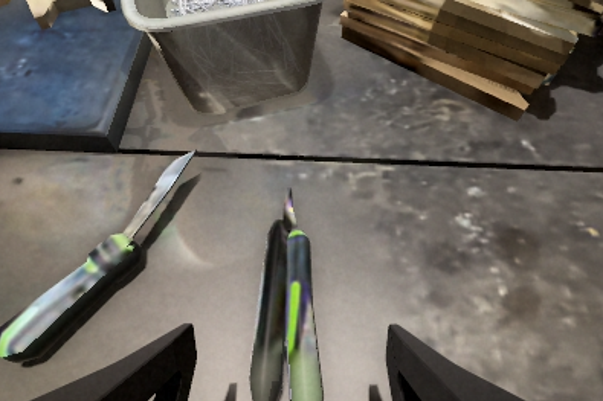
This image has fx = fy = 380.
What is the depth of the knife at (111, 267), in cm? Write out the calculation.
True span ≈ 2.1 cm
Opposite edges: (93, 248), (122, 279)
Span in the image = √((122 − 93)² + (279 − 248)²) = 42 px
Distance = focal length × true span / span in the image = 380 × 2.1 / 42 = 19.0 cm
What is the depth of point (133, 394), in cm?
8.0
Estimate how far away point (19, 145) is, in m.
0.252
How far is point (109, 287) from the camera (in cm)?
20.0
